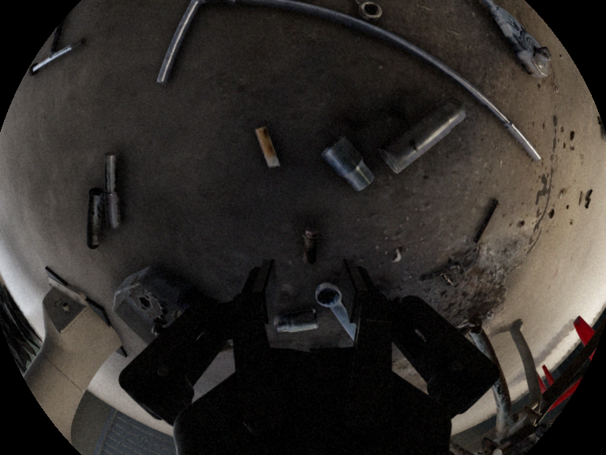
Prompt: Looking at this photo, is the bolt @ column 308, row 257 or the surface at column 415, row 318 farther from where the picture was taken?
Response: the bolt @ column 308, row 257

Prompt: The deep socket @ column 406, row 147 and the surface at column 199, row 144: which is further from the camera?
Response: the surface at column 199, row 144

Prompt: Could you estimate how far the surface at column 473, row 251 is from the camera? Roughly is fine.
Response: 19 centimeters

Prompt: The surface at column 132, row 196 is how far from the camera? Roughly is fine.
Response: 16 centimeters

Prompt: Between the surface at column 267, row 39 and the surface at column 176, row 331, which is nearer the lens?
Response: the surface at column 176, row 331

Prompt: Distance between the bolt @ column 308, row 257 and the surface at column 199, row 144 please
Roughly is fine.
Response: 12 centimeters

Prompt: What is the depth value of the surface at column 209, row 147? Roughly is fine.
Response: 15 centimeters

